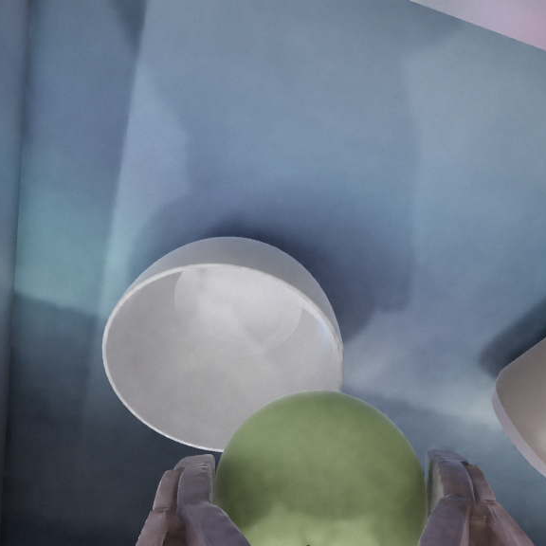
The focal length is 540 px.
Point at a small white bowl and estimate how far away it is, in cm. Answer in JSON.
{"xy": [241, 343], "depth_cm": 29.3}
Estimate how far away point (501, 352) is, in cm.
29.6
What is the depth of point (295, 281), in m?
0.216
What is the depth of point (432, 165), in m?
0.244
